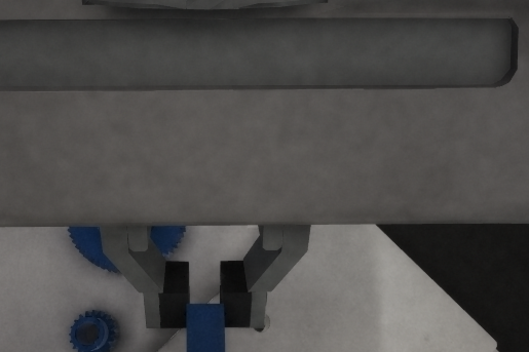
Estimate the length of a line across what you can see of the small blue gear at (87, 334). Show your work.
Real span: about 2.1 cm
Opposite edges: (70, 337), (113, 331)
Span in pixels = sqrt((113 - 70)^2 + (337 - 331)^2) = 43 px
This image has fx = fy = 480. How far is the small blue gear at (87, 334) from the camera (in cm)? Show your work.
Distance from the camera = focal length * real span / span in pixels = 480 * 2.1 / 43 = 23.4 cm
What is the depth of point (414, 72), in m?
0.113
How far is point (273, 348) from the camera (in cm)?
22.2
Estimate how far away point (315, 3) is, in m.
0.103
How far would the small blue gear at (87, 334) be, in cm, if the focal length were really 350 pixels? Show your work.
Distance from the camera = focal length * real span / span in pixels = 350 * 2.1 / 43 = 17.1 cm
